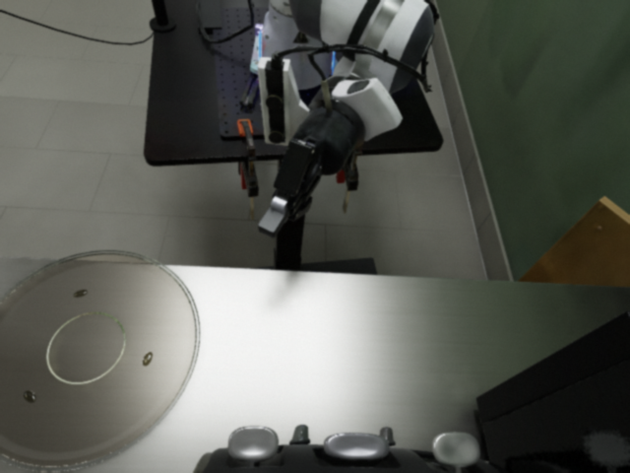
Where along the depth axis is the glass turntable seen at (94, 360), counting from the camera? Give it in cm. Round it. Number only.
51
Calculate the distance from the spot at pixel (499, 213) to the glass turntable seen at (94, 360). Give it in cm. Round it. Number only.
145
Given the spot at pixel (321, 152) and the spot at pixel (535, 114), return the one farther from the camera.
spot at pixel (535, 114)
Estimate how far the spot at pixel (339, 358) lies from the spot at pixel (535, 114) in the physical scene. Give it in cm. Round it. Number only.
122
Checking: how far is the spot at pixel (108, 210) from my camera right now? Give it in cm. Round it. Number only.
166
